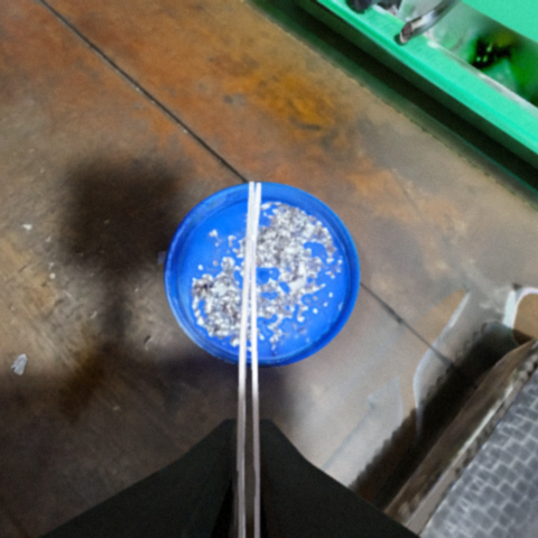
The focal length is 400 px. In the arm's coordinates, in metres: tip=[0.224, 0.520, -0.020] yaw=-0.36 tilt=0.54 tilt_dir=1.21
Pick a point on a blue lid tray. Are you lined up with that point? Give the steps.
Blue lid tray: at (288, 348)
Where the gripper would land: (252, 428)
Error right in the image ≈ 0.015 m
Error up in the image ≈ 0.032 m
Image right, in the arm's axes = (cos(yaw), sin(yaw)) = (cos(-0.36), sin(-0.36)) = (0.936, -0.352)
Image up, in the arm's axes = (-sin(yaw), cos(yaw)) = (0.352, 0.936)
Move = error right × image right + error up × image up = 0.015 × (0.936, -0.352) + 0.032 × (0.352, 0.936) = (0.025, 0.025) m
Target = tip + move = (0.224, 0.520) + (0.025, 0.025) = (0.249, 0.545) m
Distance to move = √(0.025² + 0.025²) = 0.035 m
Lined up (within 0.02 m)? 0.035 ≥ 0.02, so no
